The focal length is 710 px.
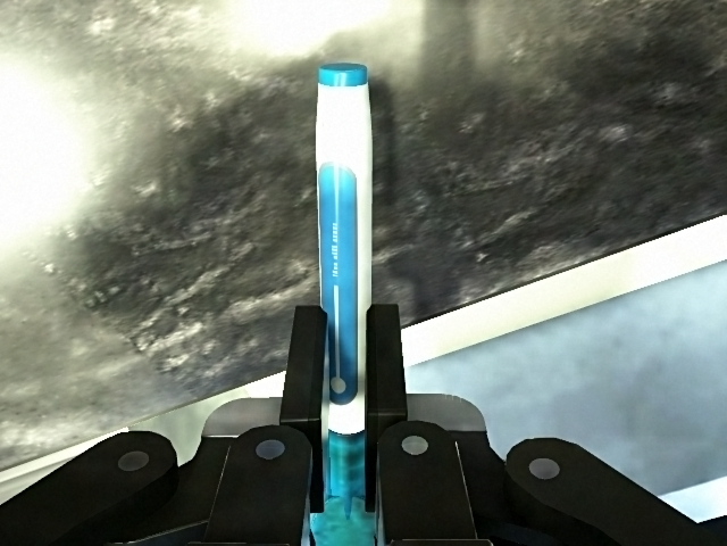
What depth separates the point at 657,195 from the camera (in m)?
0.169

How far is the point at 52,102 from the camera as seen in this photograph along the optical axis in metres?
0.159

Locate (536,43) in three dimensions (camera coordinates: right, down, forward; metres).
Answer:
(0.037, -0.049, 0.154)

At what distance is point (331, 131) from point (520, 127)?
5.8 centimetres

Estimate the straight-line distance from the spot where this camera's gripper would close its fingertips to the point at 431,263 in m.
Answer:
0.039

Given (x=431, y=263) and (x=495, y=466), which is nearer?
(x=495, y=466)

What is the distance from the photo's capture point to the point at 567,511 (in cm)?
9.1

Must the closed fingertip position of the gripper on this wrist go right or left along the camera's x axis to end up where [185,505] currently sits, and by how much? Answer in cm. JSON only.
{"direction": "left", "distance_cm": 2.1}

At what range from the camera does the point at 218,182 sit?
16.7 centimetres

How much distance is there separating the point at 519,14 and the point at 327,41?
4.1 centimetres

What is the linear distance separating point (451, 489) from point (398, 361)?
0.031 meters

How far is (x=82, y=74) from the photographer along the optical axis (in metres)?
0.156

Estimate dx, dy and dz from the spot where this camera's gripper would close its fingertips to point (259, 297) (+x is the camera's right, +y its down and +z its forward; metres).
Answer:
(-0.023, -0.009, 0.032)

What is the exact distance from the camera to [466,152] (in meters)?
0.164

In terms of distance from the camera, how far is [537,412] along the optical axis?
333 mm

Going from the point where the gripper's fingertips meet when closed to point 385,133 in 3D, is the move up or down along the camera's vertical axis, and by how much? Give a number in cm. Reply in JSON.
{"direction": "up", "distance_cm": 4.6}

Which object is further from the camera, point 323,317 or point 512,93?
point 512,93

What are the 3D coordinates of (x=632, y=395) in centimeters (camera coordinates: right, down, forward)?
(12.0, 5.4, 31.8)

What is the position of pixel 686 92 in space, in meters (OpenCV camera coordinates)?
(0.072, -0.040, 0.158)

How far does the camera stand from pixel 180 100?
0.159 meters

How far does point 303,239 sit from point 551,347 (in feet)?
0.767

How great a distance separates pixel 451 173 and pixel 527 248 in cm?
2.7

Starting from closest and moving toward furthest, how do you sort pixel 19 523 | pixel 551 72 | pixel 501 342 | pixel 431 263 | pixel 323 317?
pixel 19 523, pixel 323 317, pixel 551 72, pixel 431 263, pixel 501 342

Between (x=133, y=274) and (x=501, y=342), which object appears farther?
(x=501, y=342)

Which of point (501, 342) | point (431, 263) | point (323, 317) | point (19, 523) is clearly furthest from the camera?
point (501, 342)

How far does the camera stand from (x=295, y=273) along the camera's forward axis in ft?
0.583
